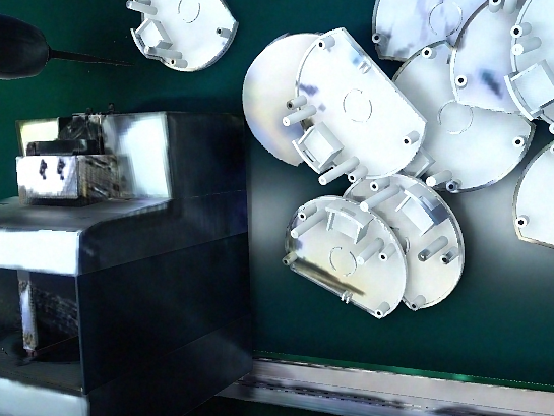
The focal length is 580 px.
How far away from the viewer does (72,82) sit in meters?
0.47

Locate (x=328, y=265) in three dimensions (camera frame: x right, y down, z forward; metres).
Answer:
(0.033, 0.036, 0.361)

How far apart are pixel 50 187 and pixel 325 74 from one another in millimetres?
167

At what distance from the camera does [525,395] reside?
1.039 feet

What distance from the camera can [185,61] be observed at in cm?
40.4

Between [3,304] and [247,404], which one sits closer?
[3,304]

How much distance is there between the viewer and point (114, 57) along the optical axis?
444 millimetres

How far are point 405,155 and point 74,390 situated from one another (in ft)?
0.67

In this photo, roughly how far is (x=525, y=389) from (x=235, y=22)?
285 millimetres

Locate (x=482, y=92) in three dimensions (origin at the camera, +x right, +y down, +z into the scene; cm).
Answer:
(10.6, -6.0, 29.4)

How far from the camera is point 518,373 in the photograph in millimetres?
317

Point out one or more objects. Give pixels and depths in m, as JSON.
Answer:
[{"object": "screw feeder machine", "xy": [142, 339], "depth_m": 0.308}]

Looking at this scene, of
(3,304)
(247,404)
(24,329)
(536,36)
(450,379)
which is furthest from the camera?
(247,404)

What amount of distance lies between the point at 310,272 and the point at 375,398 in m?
0.09

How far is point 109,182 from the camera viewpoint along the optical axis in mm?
338

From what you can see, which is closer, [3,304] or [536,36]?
[536,36]

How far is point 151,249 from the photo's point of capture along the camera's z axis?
312mm

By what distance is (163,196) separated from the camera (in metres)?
0.33
